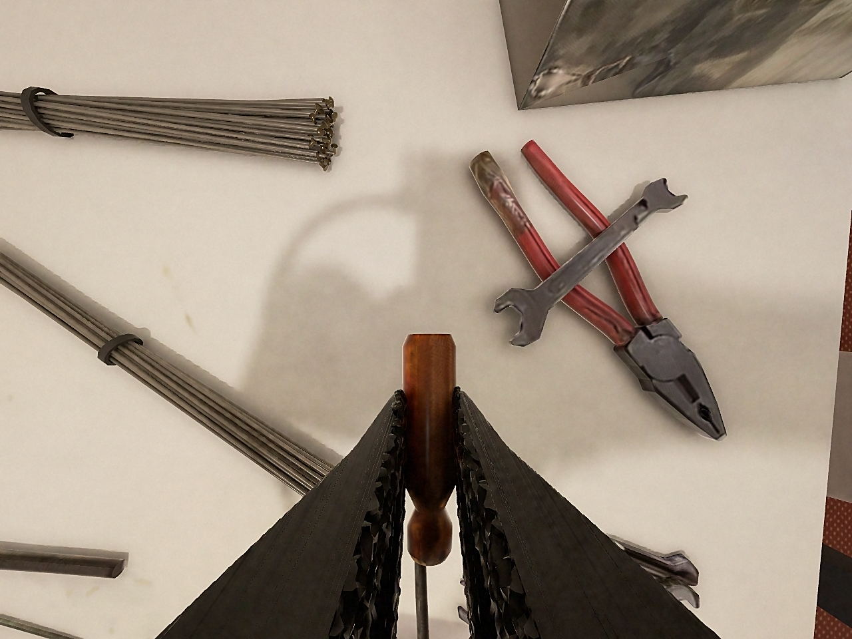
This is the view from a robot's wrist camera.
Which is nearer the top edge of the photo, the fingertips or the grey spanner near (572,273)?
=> The grey spanner near (572,273)
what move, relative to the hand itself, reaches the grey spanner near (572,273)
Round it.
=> Right 0.08 m; up 0.02 m; forward 0.08 m
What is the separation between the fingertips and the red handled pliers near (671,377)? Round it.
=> Around 0.15 m
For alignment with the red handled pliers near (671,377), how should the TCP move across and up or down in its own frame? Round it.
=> Right 0.14 m; down 0.04 m
